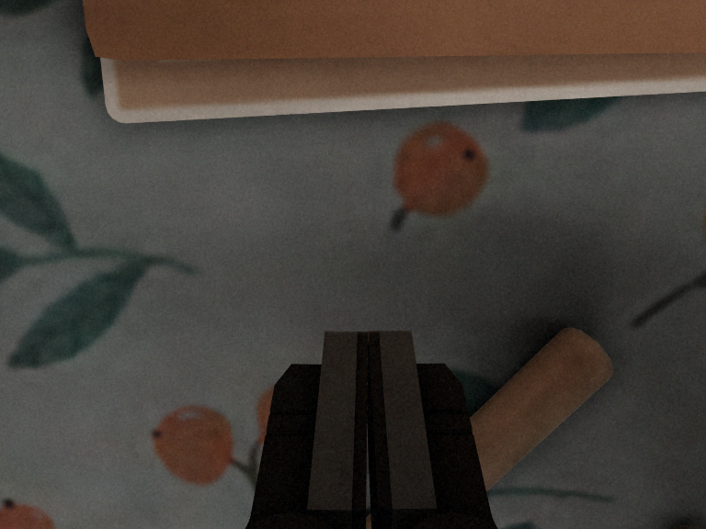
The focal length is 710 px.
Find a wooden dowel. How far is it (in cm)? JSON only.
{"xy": [521, 410], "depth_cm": 17.7}
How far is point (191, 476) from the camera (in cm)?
20.0
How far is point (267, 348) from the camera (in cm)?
18.7
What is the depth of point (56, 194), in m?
0.173
